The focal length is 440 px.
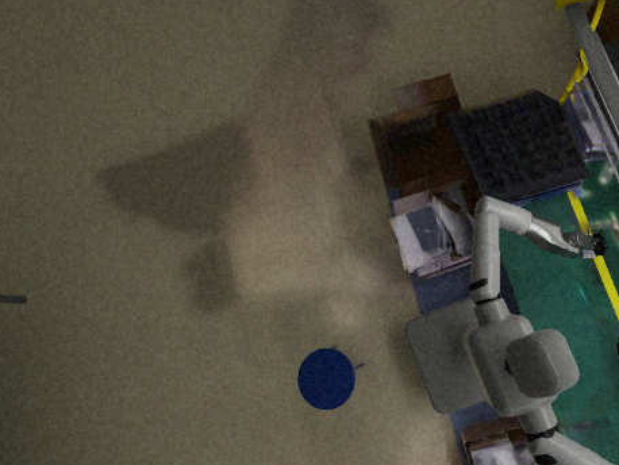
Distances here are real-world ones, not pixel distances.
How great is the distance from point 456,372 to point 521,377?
3.700ft

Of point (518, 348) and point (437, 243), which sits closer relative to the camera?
point (518, 348)

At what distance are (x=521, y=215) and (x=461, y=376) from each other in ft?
3.39

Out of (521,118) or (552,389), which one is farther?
(521,118)

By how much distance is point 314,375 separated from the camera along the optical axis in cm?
215.6

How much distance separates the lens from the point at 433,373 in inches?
84.62

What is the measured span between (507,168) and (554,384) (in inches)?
40.35

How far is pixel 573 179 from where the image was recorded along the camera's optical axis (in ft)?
5.51

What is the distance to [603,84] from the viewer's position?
1.01 meters

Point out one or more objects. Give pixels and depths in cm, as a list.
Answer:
- box (429, 271): 226.3 cm
- flat wrapped package (412, 230): 209.7 cm
- large black tray (526, 162): 173.6 cm
- stool (322, 387): 213.5 cm

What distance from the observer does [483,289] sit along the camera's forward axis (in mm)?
1305

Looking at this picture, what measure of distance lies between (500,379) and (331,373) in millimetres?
1040

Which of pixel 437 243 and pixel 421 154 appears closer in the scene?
pixel 437 243

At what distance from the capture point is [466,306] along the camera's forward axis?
2.17 meters

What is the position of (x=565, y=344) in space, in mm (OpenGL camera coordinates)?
(662, -286, -1069)

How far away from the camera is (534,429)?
1.20m

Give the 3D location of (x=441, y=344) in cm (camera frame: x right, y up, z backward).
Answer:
(67.8, -55.8, -216.7)

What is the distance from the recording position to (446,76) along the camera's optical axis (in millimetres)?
2363
